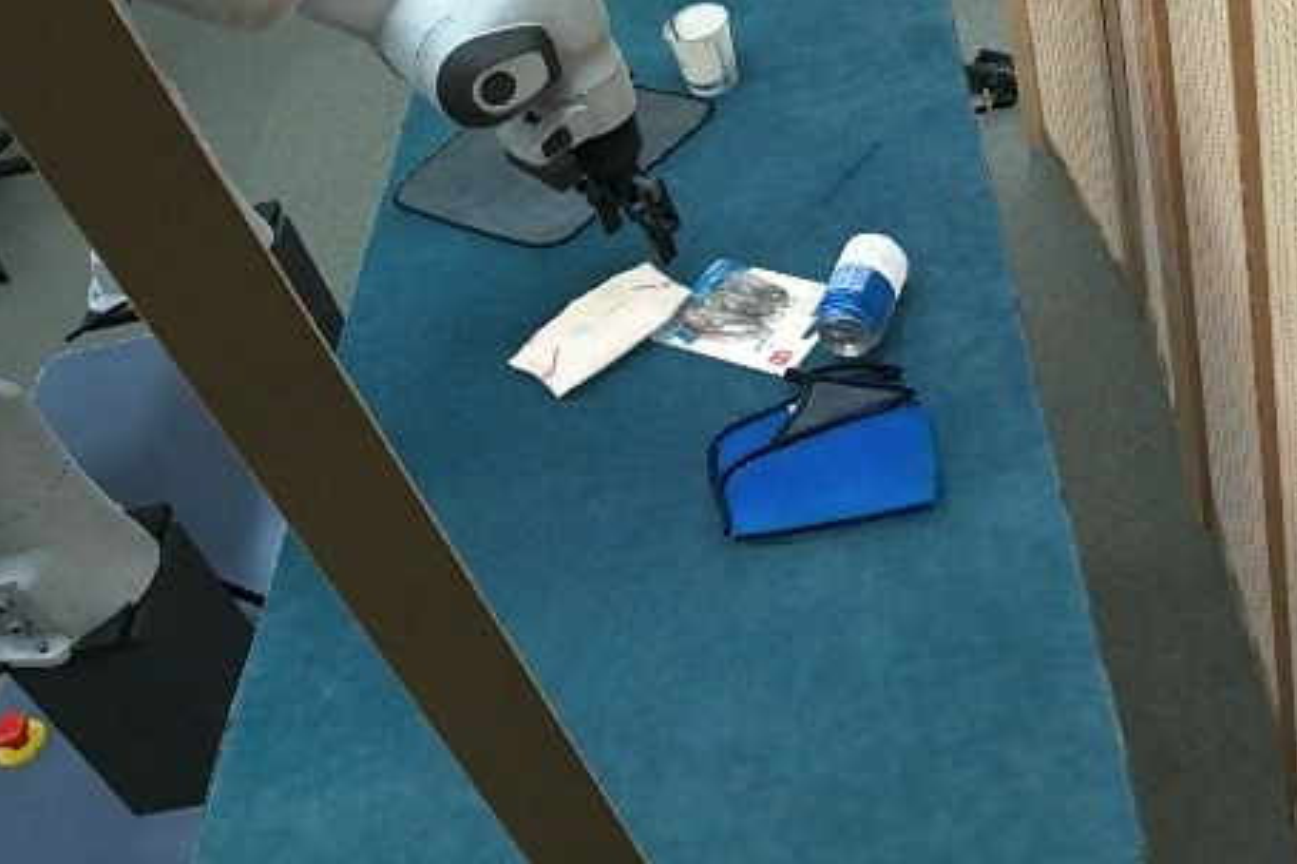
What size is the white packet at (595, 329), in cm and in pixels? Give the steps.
Real size ≈ 16.8 cm
Opposite edges: (536, 374), (666, 276)
Apparent size = √((666 − 536)² + (374 − 276)²) = 163 px
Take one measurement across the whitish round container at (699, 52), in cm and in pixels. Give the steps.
Real size ≈ 11.0 cm
Opposite edges: (691, 5), (707, 96)
Apparent size = √((707 − 691)² + (96 − 5)²) = 92 px
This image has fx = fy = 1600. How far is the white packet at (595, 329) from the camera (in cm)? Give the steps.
Depth = focal length × real size / apparent size = 1600 × 16.8 / 163 = 164.9 cm
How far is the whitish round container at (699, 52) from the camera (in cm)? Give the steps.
Depth = focal length × real size / apparent size = 1600 × 11.0 / 92 = 191.3 cm
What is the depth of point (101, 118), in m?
0.47
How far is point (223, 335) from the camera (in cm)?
52.3
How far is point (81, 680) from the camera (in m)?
1.49
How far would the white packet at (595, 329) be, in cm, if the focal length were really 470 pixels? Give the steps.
Depth = focal length × real size / apparent size = 470 × 16.8 / 163 = 48.4 cm
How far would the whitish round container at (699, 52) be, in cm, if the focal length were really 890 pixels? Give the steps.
Depth = focal length × real size / apparent size = 890 × 11.0 / 92 = 106.4 cm
